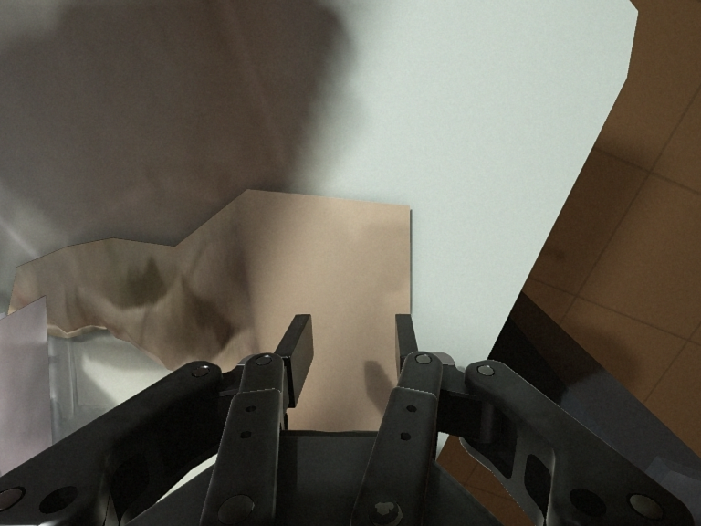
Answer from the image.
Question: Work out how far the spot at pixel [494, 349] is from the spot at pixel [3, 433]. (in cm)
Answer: Around 60.1 cm, point to point.

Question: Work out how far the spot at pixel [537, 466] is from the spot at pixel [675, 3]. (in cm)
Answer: Around 112.4 cm, point to point.

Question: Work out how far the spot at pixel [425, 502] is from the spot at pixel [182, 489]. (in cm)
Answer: Around 5.0 cm, point to point.

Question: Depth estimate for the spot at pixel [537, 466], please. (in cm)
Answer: It's roughly 8.9 cm from the lens.

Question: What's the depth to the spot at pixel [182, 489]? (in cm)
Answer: I'd estimate 7.6 cm.

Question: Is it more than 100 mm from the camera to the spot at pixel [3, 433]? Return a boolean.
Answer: true

